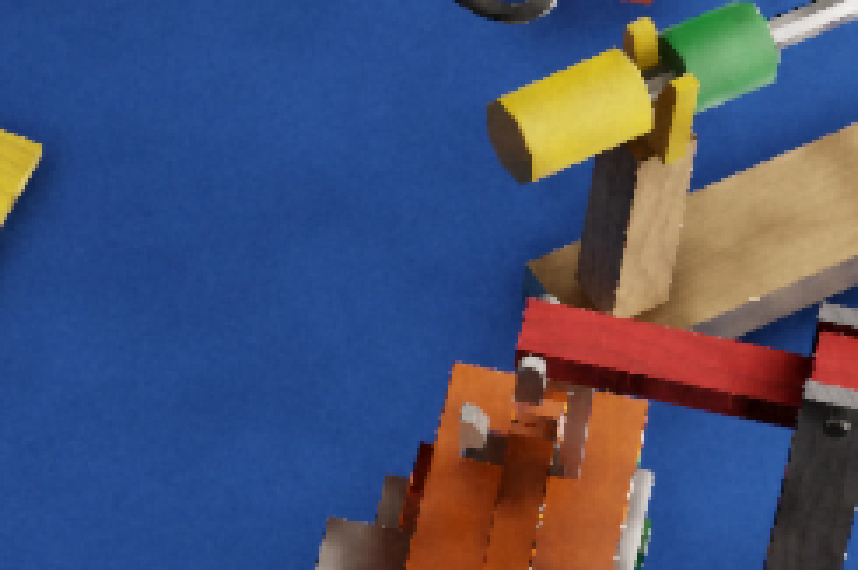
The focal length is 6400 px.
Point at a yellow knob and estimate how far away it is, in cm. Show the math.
Location: (548, 138)
Opposite edges: (494, 149), (644, 83)
Size in pixels = sqrt((644 - 494)**2 + (149 - 83)**2) = 164 px
Real size ~ 3.6 cm
Depth = focal length * real size / size in pixels = 6400 * 3.6 / 164 = 140.5 cm
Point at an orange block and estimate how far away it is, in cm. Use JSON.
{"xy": [530, 561], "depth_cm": 136.1}
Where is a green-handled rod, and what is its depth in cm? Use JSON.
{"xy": [733, 36], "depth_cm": 143.5}
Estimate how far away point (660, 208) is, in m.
1.463
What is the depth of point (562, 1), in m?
1.567
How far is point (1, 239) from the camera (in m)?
1.504
